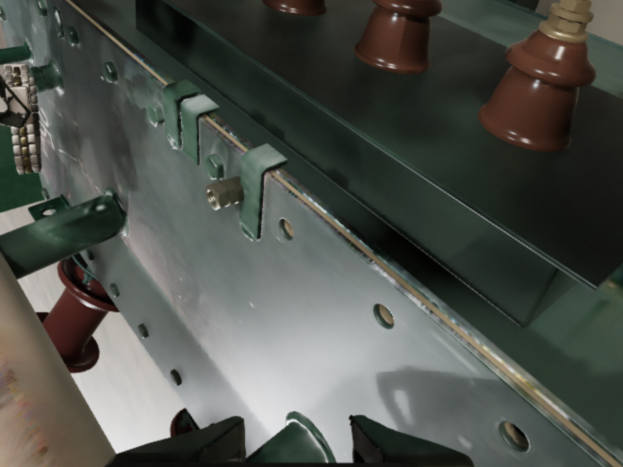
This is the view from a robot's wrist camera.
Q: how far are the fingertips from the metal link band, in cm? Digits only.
30.1
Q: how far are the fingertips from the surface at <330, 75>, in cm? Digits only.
23.2
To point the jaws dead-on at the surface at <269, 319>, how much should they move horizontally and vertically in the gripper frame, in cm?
left 2.5, down 1.7
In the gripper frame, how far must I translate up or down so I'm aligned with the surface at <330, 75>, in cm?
up 14.7
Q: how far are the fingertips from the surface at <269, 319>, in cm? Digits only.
18.1
